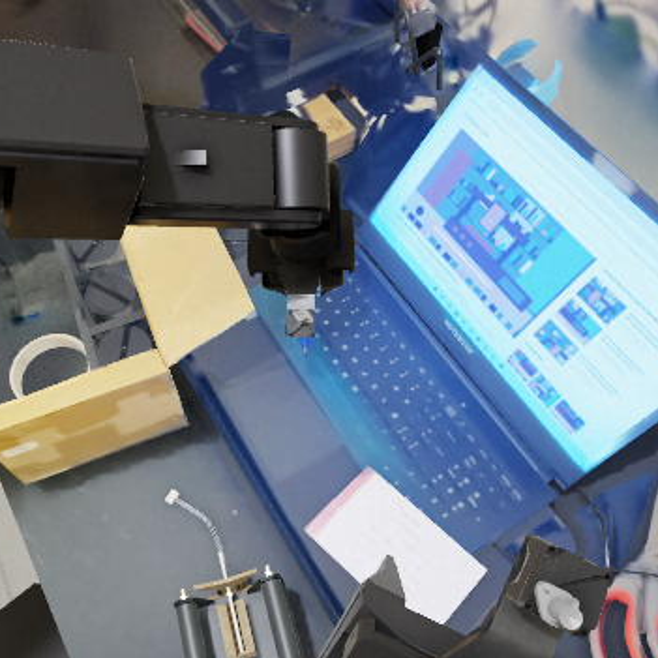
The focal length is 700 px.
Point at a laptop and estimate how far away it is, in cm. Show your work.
Location: (548, 347)
Opposite edges: (253, 474), (641, 188)
Apparent span = sqrt((641 - 253)^2 + (474 - 188)^2) = 482 px
Real span: about 42.8 cm
Depth = focal length * real span / apparent span = 700 * 42.8 / 482 = 62.2 cm
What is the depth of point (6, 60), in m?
0.408
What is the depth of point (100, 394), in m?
0.609
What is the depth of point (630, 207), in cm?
58.9
